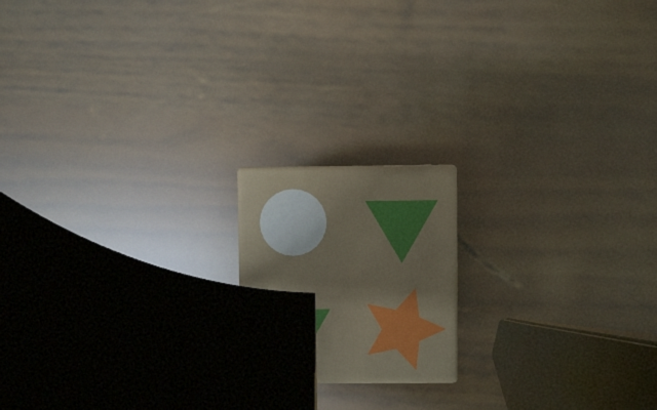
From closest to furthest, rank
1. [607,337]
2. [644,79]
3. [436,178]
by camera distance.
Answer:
[607,337] < [436,178] < [644,79]

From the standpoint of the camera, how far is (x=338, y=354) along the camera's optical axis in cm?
13.3

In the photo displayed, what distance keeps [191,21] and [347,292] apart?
10.1 centimetres

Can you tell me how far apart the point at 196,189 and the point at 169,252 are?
0.070ft

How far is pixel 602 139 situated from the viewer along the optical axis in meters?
0.179

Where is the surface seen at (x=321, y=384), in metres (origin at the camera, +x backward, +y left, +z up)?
(-0.183, 0.002, -0.055)

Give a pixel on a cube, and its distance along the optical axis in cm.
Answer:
(308,220), 13.2 cm

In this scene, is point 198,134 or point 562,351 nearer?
point 562,351

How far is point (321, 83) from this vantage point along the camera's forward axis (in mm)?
180

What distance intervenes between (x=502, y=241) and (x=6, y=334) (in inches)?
6.84

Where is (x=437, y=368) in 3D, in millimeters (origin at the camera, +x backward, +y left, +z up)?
(-132, -24, -36)

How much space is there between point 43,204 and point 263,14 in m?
0.089

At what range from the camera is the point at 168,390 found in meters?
0.020

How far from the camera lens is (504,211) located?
180 millimetres

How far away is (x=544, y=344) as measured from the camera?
0.103 metres

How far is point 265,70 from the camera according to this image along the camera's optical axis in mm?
180

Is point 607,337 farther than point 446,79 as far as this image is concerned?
No

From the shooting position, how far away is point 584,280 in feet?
0.592
